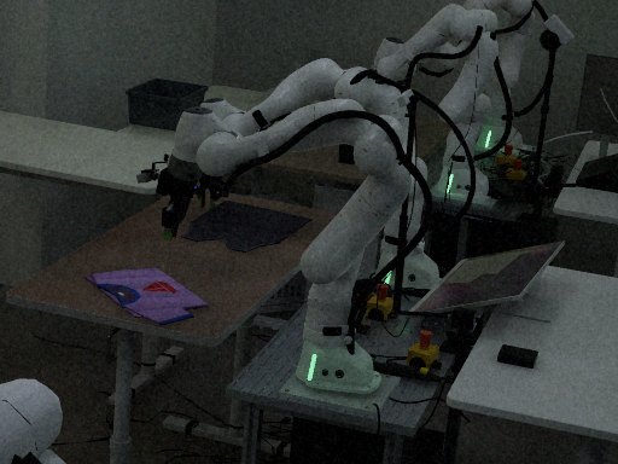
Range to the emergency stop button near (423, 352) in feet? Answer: 12.5 feet
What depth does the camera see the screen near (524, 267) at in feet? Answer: 13.9 feet
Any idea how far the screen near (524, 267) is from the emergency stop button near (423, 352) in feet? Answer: 1.9 feet
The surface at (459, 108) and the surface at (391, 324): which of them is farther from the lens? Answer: the surface at (459, 108)
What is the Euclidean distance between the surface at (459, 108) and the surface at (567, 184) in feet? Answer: 1.7 feet
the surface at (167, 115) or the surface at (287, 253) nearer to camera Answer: the surface at (287, 253)
